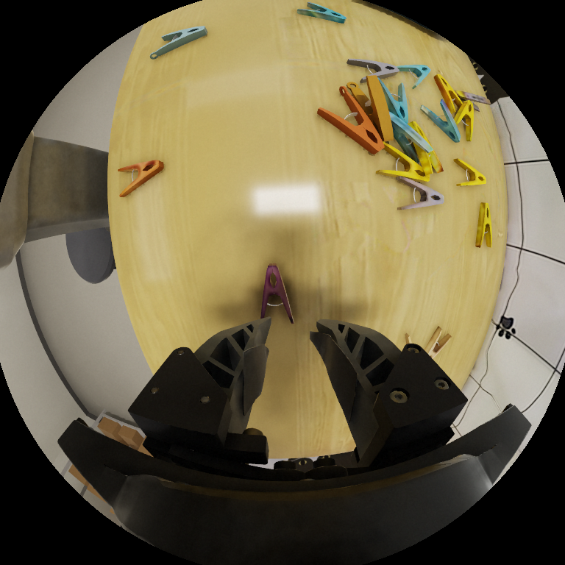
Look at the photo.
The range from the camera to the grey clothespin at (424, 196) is 14.1 cm.
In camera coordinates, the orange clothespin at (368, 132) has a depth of 12.5 cm.
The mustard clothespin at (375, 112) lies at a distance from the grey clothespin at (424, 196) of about 8.6 cm.
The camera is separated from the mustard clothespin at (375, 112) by 11.0 cm.
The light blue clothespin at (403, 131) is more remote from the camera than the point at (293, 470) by 8.1 cm.
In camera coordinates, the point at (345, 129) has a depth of 12.7 cm.
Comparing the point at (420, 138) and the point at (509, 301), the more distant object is the point at (509, 301).
